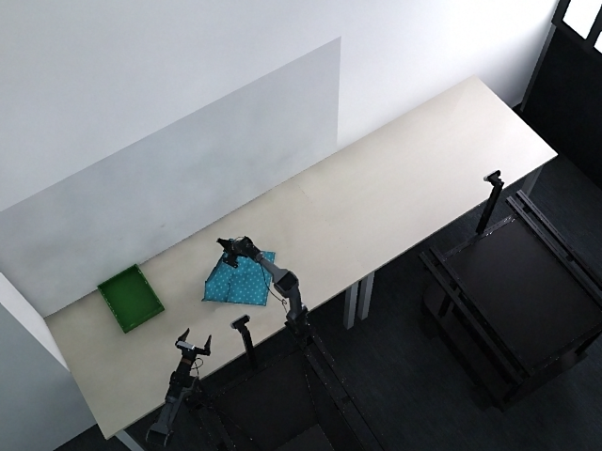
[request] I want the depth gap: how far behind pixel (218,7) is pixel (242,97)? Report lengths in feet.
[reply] 1.6 feet.
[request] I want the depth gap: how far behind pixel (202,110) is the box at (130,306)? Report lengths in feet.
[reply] 1.7 feet.
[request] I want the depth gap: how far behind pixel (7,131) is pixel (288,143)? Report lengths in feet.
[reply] 3.7 feet.
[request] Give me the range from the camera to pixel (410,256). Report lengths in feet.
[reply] Maybe 14.6 feet.
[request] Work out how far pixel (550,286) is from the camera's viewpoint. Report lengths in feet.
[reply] It's 11.6 feet away.
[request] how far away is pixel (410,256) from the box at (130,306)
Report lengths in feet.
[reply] Roughly 6.0 feet in a straight line.
